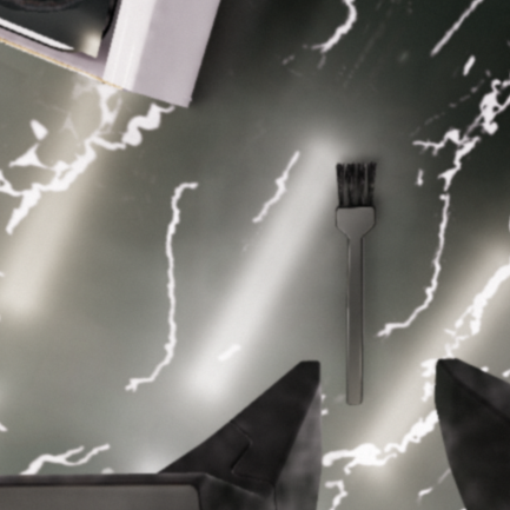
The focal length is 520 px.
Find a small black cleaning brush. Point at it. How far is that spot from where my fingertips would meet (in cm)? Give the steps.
Where the fingertips would meet: pixel (377, 384), depth ≈ 10.9 cm
Small black cleaning brush: pixel (362, 223), depth ≈ 15.8 cm
Forward = object depth - fingertip depth = 15.8 - 10.9 = 4.9 cm
Right of the fingertips ≈ 0.2 cm
Down from the fingertips ≈ -4.1 cm
Straight-line distance = sqrt(forward^2 + right^2 + down^2) = sqrt(4.9^2 + 0.2^2 + (-4.1)^2) = 6.4 cm
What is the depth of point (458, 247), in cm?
16.5
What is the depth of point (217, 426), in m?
0.184
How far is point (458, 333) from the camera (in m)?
0.175
